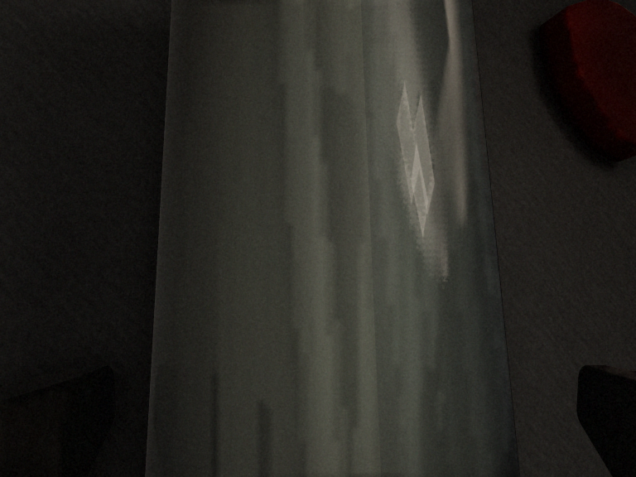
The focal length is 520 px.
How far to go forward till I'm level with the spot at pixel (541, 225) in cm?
9.1 centimeters

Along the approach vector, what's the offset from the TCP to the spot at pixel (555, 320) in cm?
8.1 centimeters

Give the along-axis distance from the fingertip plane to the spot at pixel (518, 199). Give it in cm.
9.0 centimeters

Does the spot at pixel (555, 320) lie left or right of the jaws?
right

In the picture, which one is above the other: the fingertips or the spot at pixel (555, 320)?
the spot at pixel (555, 320)

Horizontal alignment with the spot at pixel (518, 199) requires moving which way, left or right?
right

